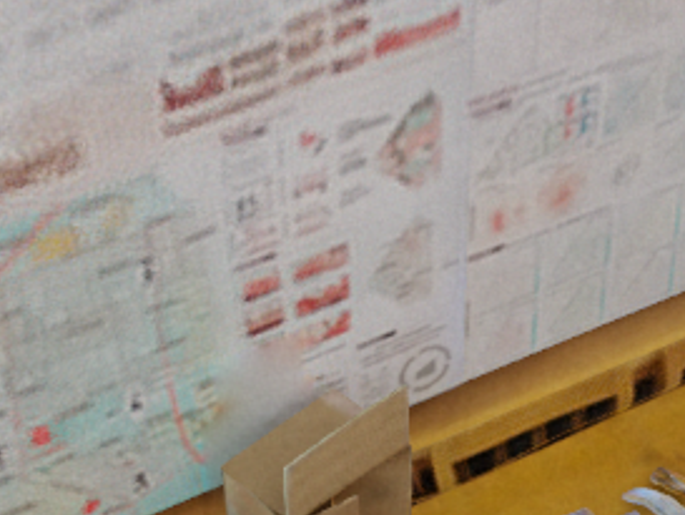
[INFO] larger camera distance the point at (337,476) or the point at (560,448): The point at (560,448).
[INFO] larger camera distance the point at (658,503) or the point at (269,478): The point at (658,503).
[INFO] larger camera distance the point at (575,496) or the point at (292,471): The point at (575,496).
